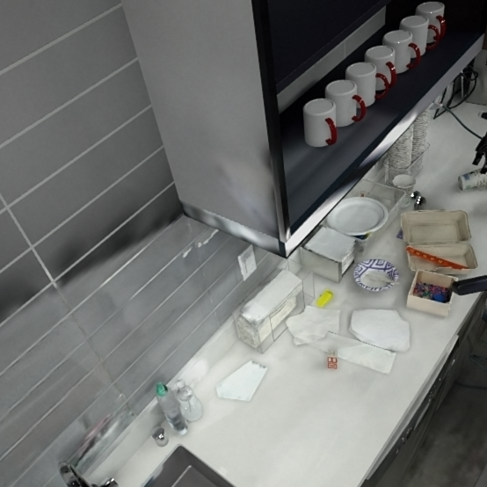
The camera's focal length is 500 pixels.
Is the mug located at 319,134 small enough across to fit a 0.04 m opening? Answer yes or no. Answer: No.
Edge to edge, how wide is the loose paper towel located at 381,320? Round it. Tell me briefly. Answer: About 0.2 m across.
What's the z-distance of the beige clamshell food container located at 431,224 from the camera? Round it. Tell me briefly. Answer: 2.0 m from the camera.
